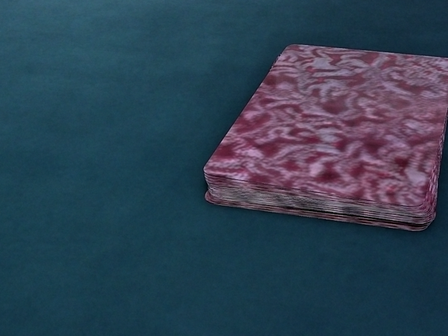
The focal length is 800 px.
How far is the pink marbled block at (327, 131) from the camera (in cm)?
22.2
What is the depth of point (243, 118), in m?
0.233
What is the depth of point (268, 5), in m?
0.328
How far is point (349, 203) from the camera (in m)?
0.195
